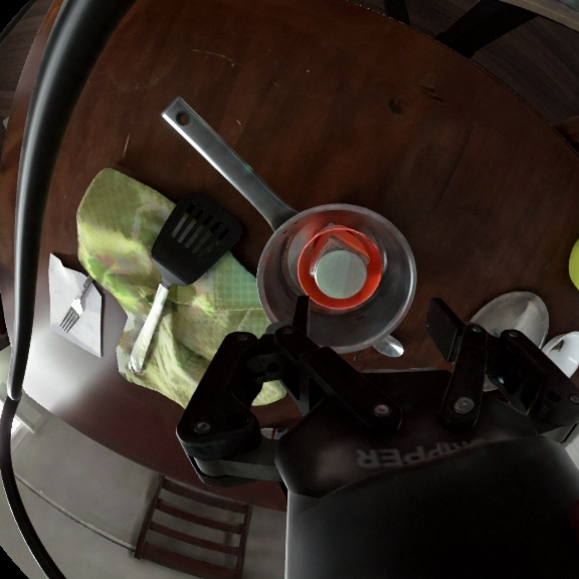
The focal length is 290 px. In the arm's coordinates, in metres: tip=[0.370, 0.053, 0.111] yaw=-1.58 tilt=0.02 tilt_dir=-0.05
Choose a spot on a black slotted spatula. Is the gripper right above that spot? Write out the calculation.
Black slotted spatula: pixel (167, 253)
Spot straight below the gripper: (356, 271)
Gap right in the picture ≈ -0.200 m
Gap up in the picture ≈ -0.003 m
Picture right, in the arm's axes = (cos(yaw), sin(yaw)) = (cos(-1.58), sin(-1.58)) = (-0.009, -1.000)
Picture up, in the arm's axes = (-sin(yaw), cos(yaw)) = (1.000, -0.009)
Move = gap right × picture right + gap up × picture up = -0.200 × (-0.009, -1.000) + (-0.003) × (1.000, -0.009) = (-0.001, 0.200) m
Target = tip + move = (0.370, 0.053) + (-0.001, 0.200) = (0.369, 0.253) m
Distance to move = √((-0.001)² + 0.200²) = 0.200 m
Lined up (within 0.02 m)? 0.200 ≥ 0.02, so no
